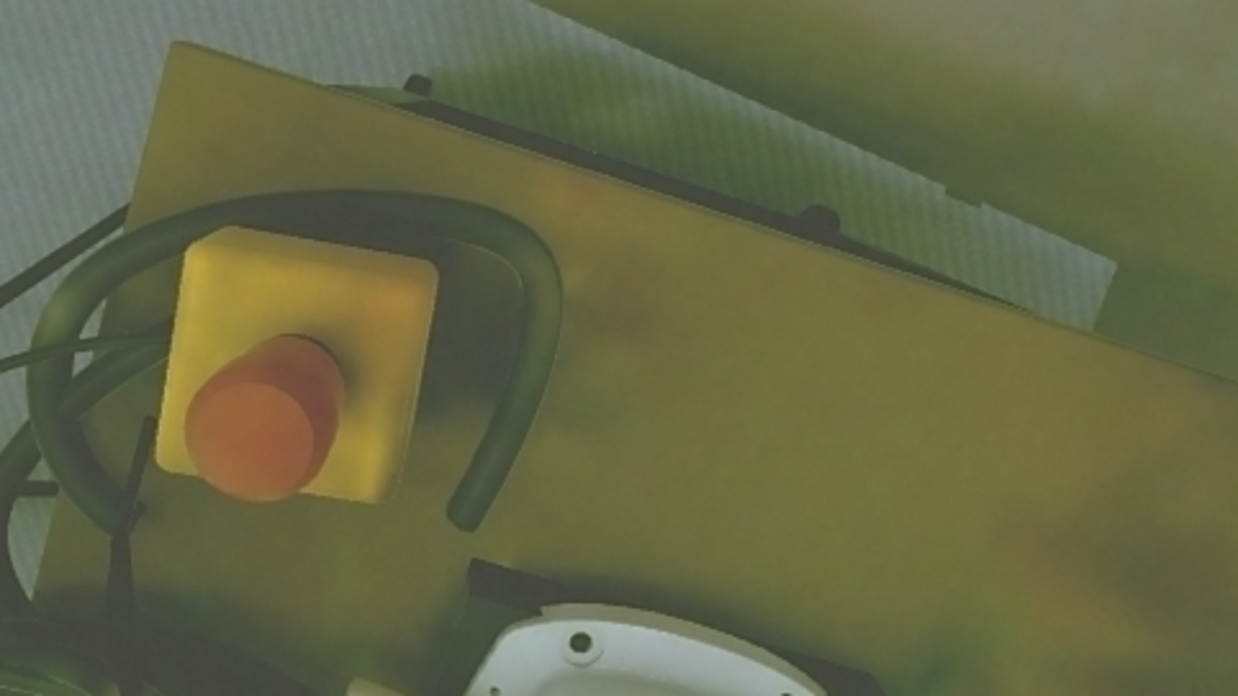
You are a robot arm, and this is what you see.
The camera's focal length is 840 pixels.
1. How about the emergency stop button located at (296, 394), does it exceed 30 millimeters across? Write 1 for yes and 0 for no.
1
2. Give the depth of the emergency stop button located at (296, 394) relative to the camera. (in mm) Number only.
207
